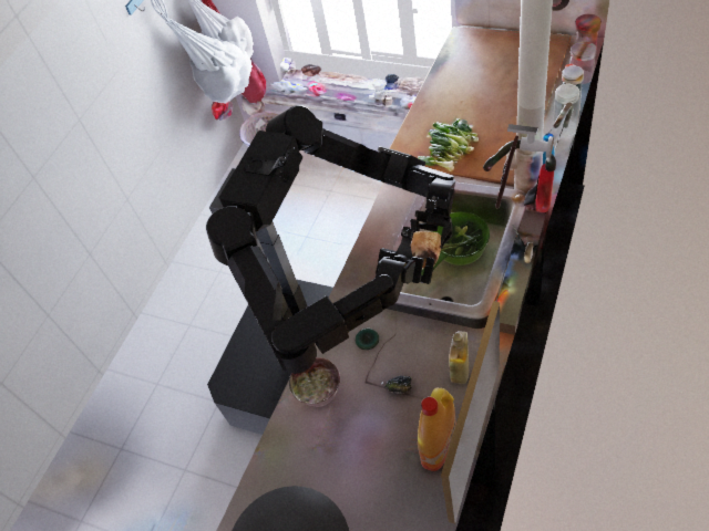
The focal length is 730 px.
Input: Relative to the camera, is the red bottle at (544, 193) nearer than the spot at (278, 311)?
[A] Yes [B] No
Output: [B] No
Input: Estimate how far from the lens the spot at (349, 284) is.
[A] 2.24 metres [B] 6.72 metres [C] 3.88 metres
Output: [A] 2.24 metres
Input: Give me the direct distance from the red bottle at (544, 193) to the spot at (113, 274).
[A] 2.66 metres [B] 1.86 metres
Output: [B] 1.86 metres
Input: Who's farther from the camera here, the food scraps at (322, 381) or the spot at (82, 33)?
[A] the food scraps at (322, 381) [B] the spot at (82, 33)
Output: [B] the spot at (82, 33)
